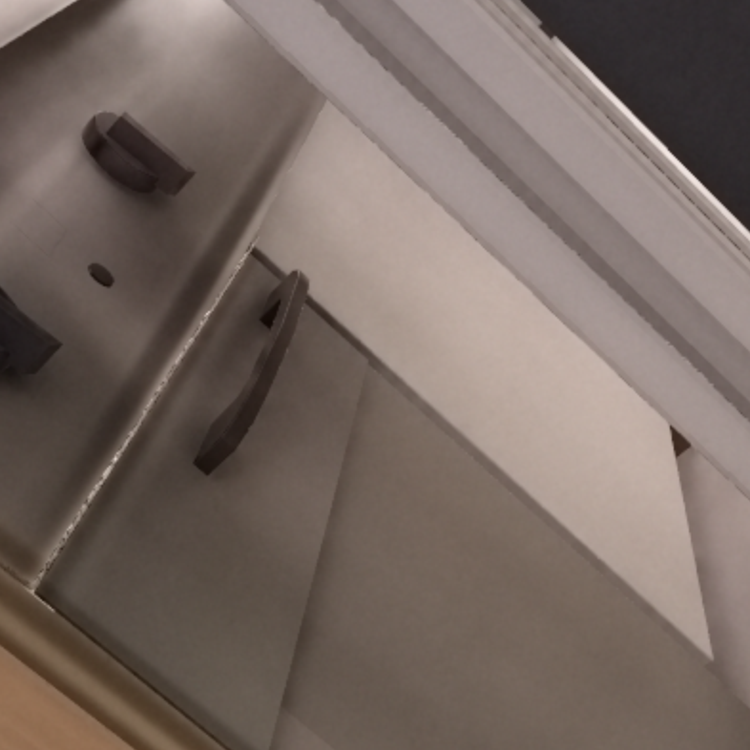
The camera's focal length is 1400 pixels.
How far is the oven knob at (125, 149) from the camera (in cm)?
60.9
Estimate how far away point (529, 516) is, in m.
0.699
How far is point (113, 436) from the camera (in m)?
0.475
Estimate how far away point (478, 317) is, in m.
0.845
